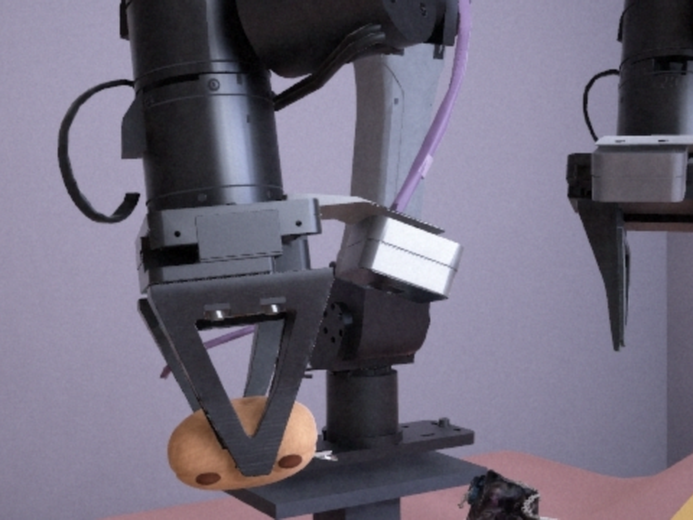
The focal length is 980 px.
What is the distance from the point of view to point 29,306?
2162 mm

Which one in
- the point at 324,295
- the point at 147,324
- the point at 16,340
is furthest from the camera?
the point at 16,340

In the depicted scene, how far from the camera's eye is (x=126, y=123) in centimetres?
39.5

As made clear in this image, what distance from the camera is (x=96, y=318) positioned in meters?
2.242

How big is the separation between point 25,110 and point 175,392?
740 millimetres

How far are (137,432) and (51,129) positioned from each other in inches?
28.73

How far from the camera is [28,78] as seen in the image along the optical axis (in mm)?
2148

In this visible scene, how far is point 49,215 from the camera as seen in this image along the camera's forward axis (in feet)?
7.154

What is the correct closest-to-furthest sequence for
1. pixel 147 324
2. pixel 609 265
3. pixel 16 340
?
pixel 147 324 → pixel 609 265 → pixel 16 340

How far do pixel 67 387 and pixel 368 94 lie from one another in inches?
64.17

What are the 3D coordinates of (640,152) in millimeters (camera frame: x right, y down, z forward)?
(137, -50, 458)

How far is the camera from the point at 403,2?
0.361 m

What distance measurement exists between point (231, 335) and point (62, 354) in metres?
1.561

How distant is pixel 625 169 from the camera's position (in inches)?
17.96

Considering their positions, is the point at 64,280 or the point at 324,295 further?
the point at 64,280

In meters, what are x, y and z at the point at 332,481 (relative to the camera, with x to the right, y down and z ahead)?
(-0.012, 0.186, 0.822)

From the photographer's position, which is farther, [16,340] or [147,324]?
[16,340]

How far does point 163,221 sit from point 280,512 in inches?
17.97

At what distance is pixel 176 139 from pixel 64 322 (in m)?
1.917

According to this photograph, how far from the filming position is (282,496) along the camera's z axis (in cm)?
77.9

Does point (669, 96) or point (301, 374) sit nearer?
point (301, 374)

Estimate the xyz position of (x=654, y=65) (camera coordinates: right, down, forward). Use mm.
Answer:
(167, -105, 533)

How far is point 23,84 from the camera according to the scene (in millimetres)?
2144
